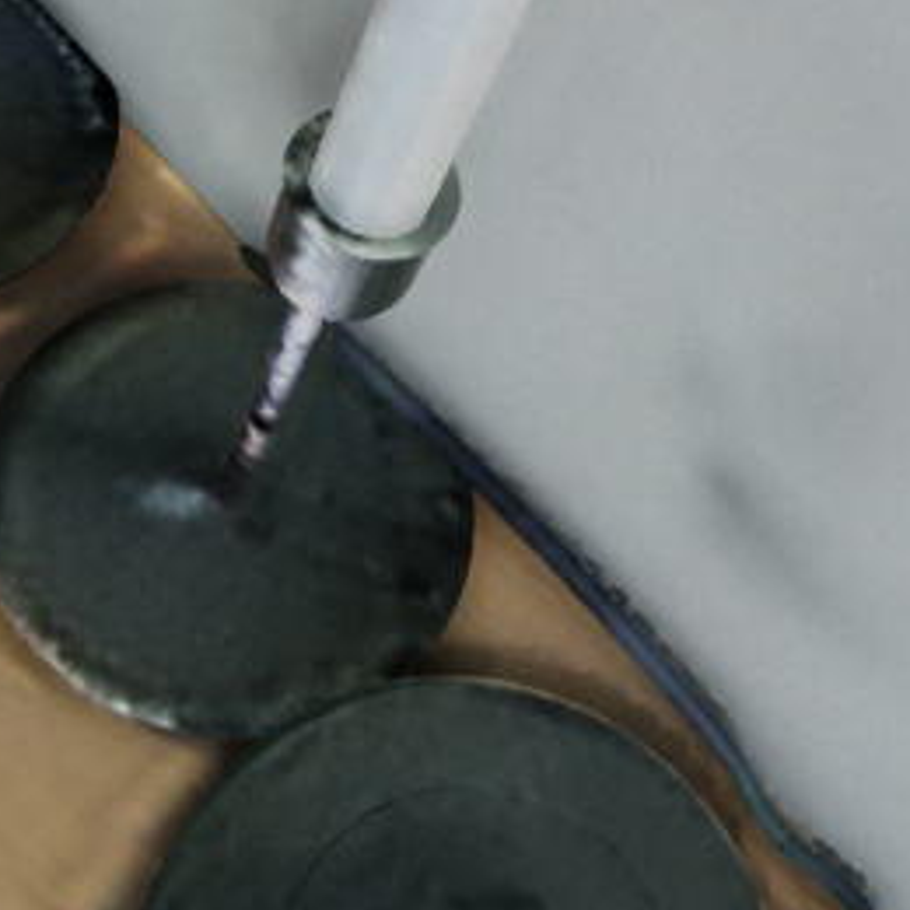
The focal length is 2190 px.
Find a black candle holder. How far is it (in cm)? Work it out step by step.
Location: (173, 603)
Edges: (145, 290), (437, 640)
Apparent span = sqrt((437 - 145)^2 + (640 - 290)^2) = 456 px
Actual span: about 11.2 cm
Depth = focal length * actual span / apparent span = 2190 * 11.2 / 456 = 53.8 cm
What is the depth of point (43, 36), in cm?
56.8
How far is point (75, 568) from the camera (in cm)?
49.5
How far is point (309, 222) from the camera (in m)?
0.40
